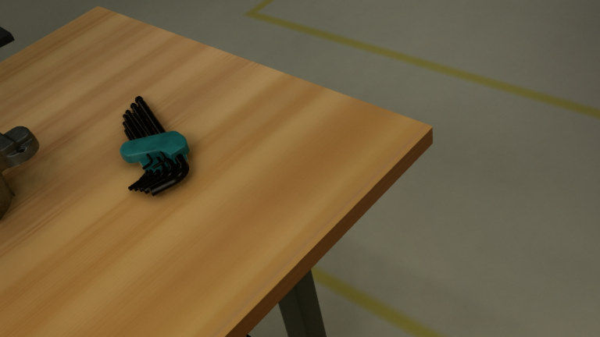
I'm wondering how far point (128, 237) is from point (197, 72). Give it in cm. Digits only.

27.6

I'm wondering how far point (286, 289) is from point (308, 116). Give it in cm. Digits only.

22.4

I'm wondering how far point (239, 274) is from point (122, 232). Give it in cm. Digits only.

13.8

What distance separates point (197, 72) from the camera, in cm? Digits only.

83.7

Point (128, 237) is how far from the camera, in cm? Digits only.

63.6

Has point (286, 289) got more than 75cm of space between it and the camera? Reply YES or NO.

NO

Tell me the distance from the viewpoint to point (308, 116). Give it in cm. Digits only.

73.3

